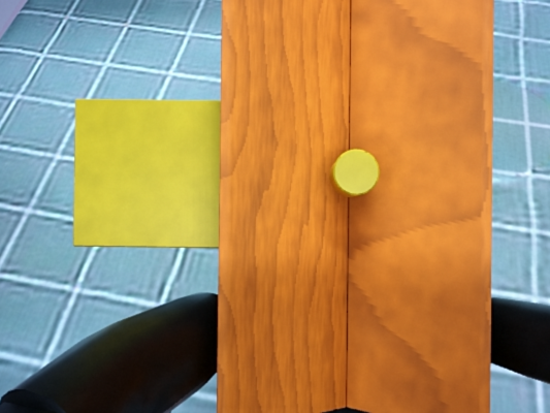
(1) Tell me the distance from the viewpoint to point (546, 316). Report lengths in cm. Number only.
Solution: 8.6
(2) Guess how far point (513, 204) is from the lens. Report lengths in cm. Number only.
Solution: 25.5
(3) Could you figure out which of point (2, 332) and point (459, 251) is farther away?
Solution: point (2, 332)
